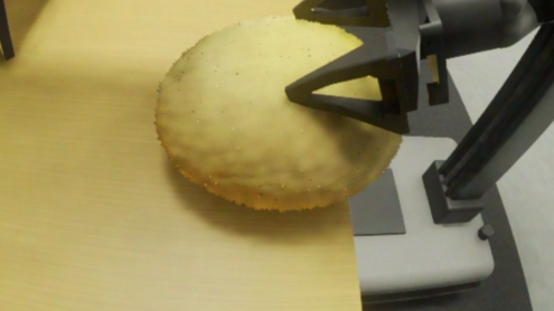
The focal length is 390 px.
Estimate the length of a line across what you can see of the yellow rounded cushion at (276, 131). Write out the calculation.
Physical size ≈ 15.1 cm
Edges: (231, 25), (309, 209)
Size in the image = sqrt((309 - 231)^2 + (209 - 25)^2) = 200 px
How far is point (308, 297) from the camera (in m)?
0.27
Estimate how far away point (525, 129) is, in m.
0.64
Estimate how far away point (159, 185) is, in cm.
32.7
